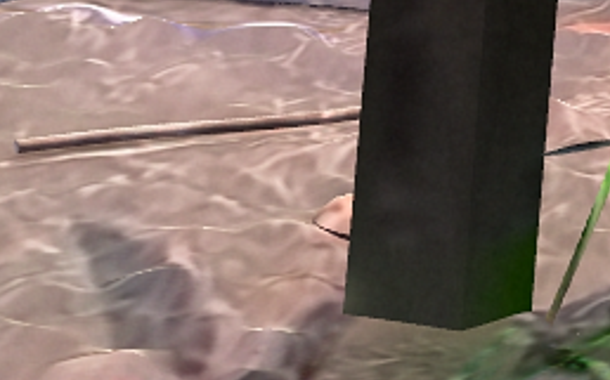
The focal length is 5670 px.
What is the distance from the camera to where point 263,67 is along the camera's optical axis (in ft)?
10.025

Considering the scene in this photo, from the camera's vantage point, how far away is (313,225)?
9.335 feet

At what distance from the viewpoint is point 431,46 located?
269.4 cm

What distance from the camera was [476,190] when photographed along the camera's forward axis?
2.722 meters

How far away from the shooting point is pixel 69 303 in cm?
273.4

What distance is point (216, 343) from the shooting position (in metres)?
2.709

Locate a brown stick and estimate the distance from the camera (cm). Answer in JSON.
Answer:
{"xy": [102, 140], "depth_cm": 292.9}

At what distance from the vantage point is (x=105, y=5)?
313.6cm

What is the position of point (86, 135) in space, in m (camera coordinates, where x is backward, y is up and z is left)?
(-2.925, 0.028, 0.113)

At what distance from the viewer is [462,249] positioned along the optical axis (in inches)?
107.48
